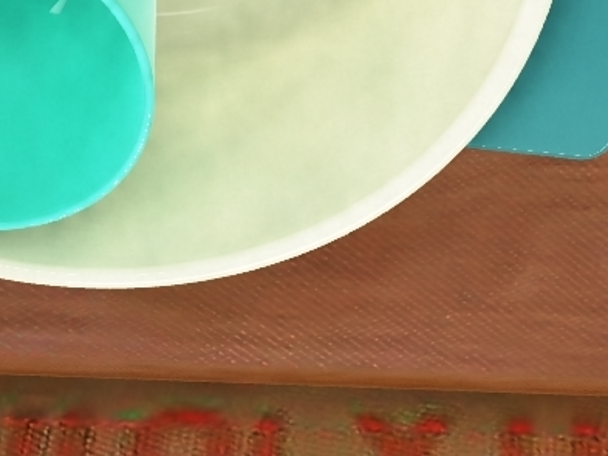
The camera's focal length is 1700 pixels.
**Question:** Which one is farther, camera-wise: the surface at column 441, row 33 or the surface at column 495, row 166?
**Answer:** surface at column 495, row 166

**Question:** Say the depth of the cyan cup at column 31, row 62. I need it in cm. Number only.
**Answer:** 25.0

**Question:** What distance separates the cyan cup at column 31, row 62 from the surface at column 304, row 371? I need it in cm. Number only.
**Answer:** 11.5

